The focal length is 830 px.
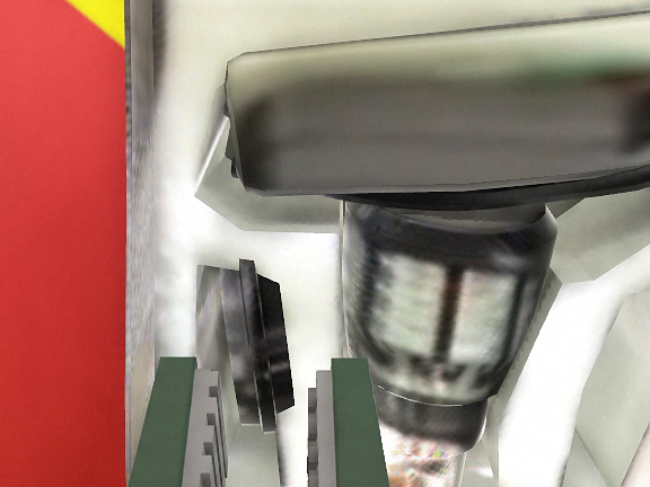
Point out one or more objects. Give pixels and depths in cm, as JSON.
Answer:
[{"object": "dark rounded block", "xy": [490, 134], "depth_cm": 12.6}, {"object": "black ring", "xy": [245, 341], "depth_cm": 13.7}]

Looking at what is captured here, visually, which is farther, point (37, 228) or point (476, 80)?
point (37, 228)

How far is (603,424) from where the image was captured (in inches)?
6.46

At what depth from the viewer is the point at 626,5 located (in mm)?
125

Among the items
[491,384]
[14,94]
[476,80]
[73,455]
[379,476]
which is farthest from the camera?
[73,455]

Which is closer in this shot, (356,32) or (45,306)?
(356,32)

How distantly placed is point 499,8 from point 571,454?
9.1cm

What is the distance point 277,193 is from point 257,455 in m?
0.057

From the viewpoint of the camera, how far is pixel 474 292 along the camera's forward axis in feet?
0.445

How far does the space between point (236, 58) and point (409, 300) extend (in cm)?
4.8

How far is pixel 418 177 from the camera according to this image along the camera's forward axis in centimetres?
12.9

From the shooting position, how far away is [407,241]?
13.4 cm

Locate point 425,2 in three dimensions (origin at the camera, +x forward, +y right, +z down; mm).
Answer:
(125, 15, -36)

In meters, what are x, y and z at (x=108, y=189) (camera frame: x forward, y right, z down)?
(0.181, -0.048, -0.012)

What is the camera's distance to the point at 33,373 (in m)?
0.194

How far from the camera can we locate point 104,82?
17.4cm

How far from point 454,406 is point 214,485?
6.2cm

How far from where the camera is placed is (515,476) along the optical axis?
0.492ft
